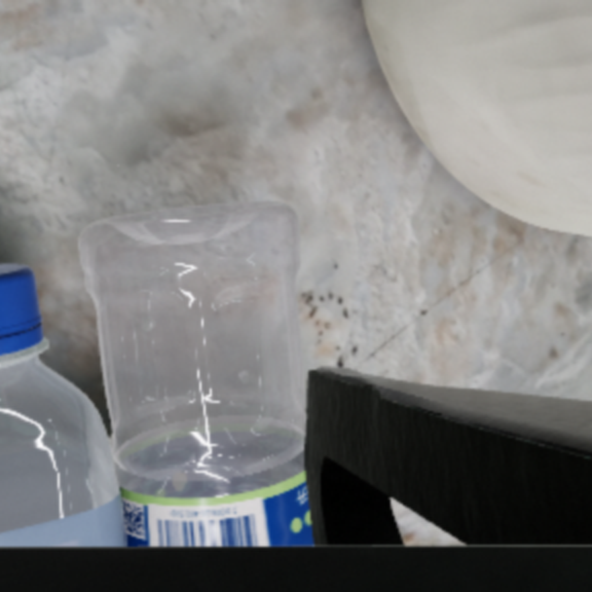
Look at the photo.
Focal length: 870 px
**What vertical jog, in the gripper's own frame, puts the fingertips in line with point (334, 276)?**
1.9in down

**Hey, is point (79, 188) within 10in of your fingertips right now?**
yep

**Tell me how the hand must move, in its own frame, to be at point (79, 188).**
1.1in to the left, then 0.4in down, then 6.5in forward

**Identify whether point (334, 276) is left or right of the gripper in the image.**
right

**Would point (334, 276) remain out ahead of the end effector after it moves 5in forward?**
yep

